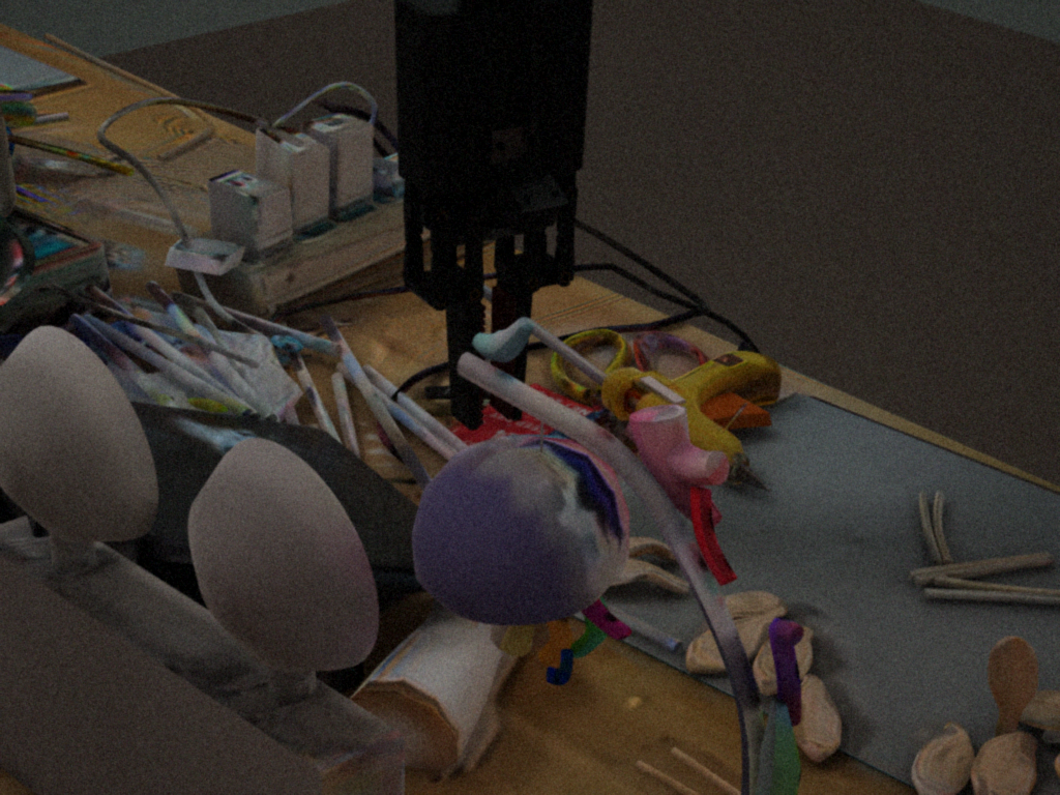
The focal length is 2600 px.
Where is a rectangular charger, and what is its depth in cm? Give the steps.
Position in the image: (237, 194)
Edges: (210, 218), (290, 211)
Size in the image = sqrt((290 - 210)**2 + (218 - 211)**2) = 80 px
Real size ~ 5.0 cm
Distance from the camera = focal length * real size / size in the image = 2600 * 5.0 / 80 = 162.5 cm
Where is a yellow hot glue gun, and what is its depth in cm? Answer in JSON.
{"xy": [733, 384], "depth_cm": 149.4}
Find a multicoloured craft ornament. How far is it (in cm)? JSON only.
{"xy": [540, 537], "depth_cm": 91.8}
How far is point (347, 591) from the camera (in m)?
0.95
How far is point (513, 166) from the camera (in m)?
1.30
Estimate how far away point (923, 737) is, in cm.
119.6
